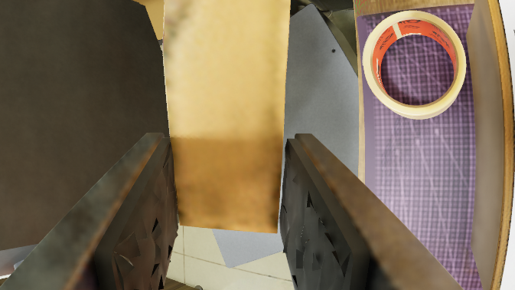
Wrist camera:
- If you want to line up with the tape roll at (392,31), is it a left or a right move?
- I'd say right.
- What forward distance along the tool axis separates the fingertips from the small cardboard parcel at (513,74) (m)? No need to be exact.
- Roughly 0.08 m.
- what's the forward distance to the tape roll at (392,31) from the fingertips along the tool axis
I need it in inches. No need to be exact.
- Approximately 9 in.
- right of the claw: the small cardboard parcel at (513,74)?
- Yes
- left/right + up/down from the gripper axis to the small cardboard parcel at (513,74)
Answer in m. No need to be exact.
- The gripper should go 0.16 m right and 0.03 m up.
